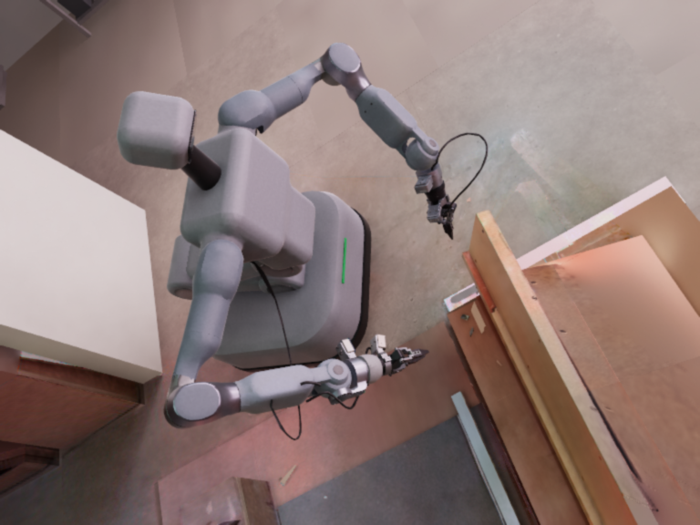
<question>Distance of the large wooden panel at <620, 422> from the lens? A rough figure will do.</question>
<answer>1.3m.</answer>
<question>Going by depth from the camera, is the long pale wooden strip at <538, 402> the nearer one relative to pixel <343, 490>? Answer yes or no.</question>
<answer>Yes.</answer>
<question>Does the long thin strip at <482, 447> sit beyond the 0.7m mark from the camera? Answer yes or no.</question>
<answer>Yes.</answer>
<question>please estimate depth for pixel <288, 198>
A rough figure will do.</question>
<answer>1.7m.</answer>
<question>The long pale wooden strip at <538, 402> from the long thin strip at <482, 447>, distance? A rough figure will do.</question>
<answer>0.2m.</answer>
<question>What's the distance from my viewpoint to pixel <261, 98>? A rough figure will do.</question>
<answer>1.6m.</answer>
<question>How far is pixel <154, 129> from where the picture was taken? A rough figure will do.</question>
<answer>1.3m.</answer>
